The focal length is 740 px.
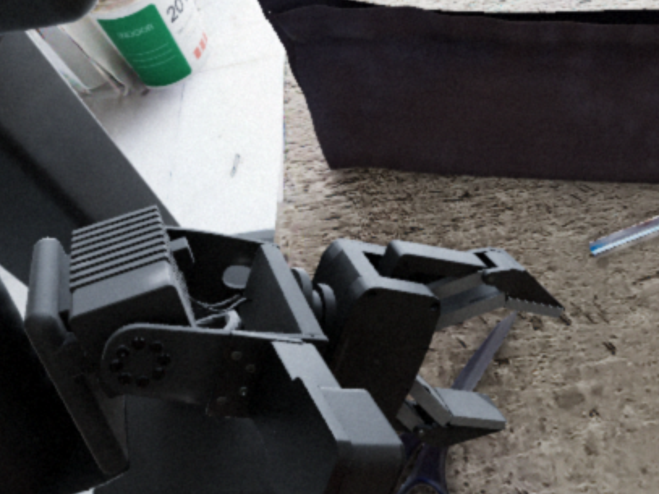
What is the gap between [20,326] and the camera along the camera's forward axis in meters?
0.330

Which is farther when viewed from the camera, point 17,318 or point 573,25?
point 573,25

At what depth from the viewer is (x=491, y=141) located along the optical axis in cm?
64.1

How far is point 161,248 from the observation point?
324 mm

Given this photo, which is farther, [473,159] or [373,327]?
[473,159]

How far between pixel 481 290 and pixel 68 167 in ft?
2.120

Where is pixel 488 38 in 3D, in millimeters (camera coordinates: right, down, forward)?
(117, -154, 546)

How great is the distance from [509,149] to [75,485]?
0.453m

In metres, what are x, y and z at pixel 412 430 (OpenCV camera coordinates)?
(0.046, 0.101, 0.404)

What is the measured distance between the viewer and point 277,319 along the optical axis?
1.118ft

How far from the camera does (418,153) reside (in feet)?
2.235

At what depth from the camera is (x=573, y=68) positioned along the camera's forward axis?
54.0cm

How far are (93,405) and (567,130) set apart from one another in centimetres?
44.3

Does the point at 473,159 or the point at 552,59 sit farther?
the point at 473,159

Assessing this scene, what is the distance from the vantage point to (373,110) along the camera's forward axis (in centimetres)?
65.0

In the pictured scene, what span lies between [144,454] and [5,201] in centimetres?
61.6

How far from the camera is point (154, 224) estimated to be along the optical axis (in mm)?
349

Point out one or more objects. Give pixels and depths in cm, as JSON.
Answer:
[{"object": "black handled scissors", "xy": [436, 462], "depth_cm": 54.0}]
